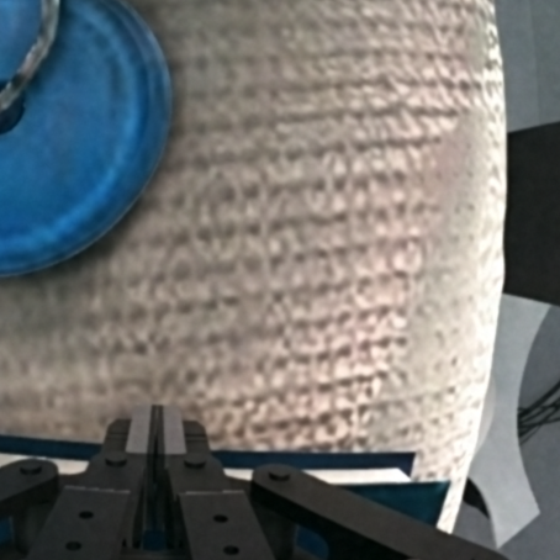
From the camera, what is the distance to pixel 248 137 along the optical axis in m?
0.163

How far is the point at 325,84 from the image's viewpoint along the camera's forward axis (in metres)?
0.168

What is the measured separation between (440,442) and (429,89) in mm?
134

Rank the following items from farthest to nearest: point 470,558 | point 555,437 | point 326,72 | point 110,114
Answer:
1. point 555,437
2. point 326,72
3. point 110,114
4. point 470,558

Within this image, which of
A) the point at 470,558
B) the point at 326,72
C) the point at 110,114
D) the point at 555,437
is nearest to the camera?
the point at 470,558

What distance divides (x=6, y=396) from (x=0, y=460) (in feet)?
0.073

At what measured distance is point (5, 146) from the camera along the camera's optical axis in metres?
0.137

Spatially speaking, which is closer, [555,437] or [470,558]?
[470,558]

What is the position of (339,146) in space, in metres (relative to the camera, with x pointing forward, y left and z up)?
(0.171, -0.021, 0.045)

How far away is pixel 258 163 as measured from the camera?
0.539 ft

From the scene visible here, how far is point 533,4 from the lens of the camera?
105.4 cm

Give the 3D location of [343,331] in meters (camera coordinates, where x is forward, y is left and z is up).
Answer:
(0.177, -0.022, -0.017)

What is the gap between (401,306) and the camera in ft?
0.596

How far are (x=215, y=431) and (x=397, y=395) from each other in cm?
6.9

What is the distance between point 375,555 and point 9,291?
13.2 cm

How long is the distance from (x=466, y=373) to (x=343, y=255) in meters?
0.073

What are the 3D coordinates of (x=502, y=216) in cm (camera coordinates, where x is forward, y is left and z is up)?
(19.9, -9.3, 2.7)

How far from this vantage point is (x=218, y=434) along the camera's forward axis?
0.170 m

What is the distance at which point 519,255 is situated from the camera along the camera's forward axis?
0.398 meters

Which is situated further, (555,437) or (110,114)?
(555,437)

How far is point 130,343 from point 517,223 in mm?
358

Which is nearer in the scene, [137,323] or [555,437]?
[137,323]

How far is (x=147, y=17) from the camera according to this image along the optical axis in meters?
0.151
